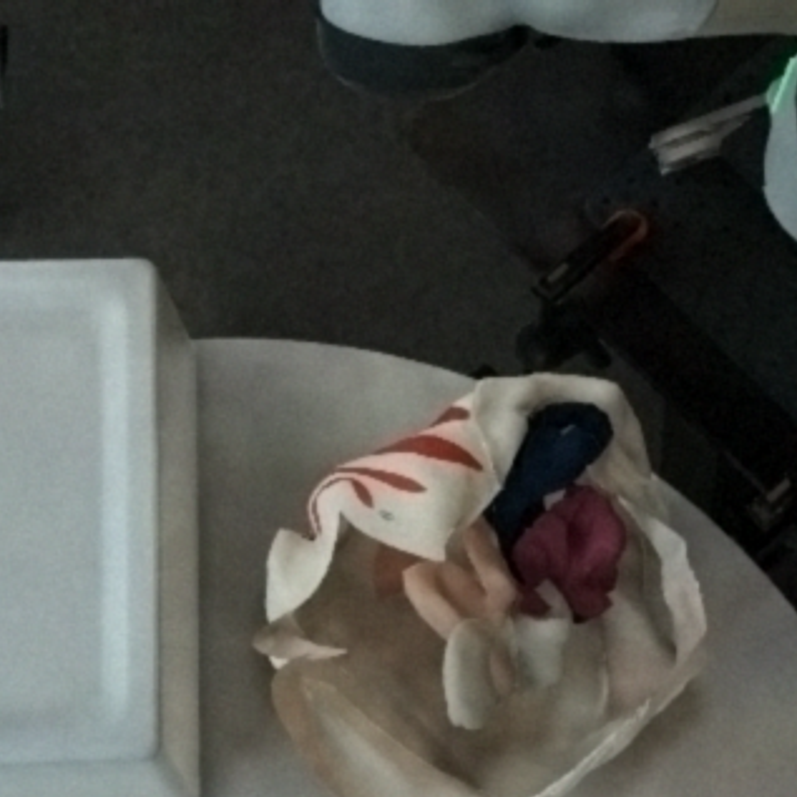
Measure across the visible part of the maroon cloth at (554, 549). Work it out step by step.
True span ≈ 7.0 cm
Edges: (515, 543), (618, 560)
Apparent span = sqrt((618 - 515)^2 + (560 - 543)^2) = 104 px
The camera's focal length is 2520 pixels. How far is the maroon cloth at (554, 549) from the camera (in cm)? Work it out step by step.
Depth = focal length * true span / apparent span = 2520 * 7.0 / 104 = 169.6 cm
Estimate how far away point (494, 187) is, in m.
1.892
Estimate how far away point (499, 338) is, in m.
2.692
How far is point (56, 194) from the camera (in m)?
2.740
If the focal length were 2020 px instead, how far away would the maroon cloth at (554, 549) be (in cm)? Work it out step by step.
Depth = focal length * true span / apparent span = 2020 * 7.0 / 104 = 136.0 cm
